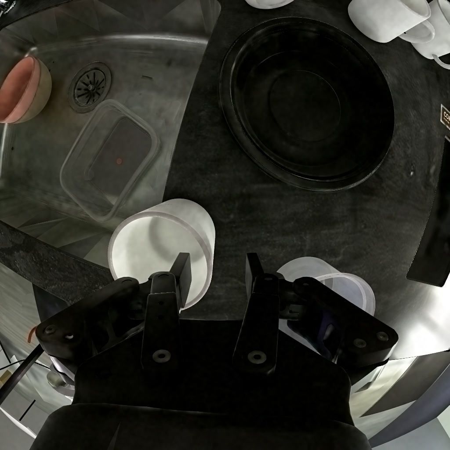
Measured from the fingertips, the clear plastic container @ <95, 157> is 35 cm away.
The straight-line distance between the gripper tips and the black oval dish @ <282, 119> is 16 cm.
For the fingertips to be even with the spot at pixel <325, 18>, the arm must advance 8 cm.
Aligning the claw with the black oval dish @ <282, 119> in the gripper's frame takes 6 cm to the right and 12 cm up.
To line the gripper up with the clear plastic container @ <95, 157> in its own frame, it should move 24 cm to the left and 11 cm up.
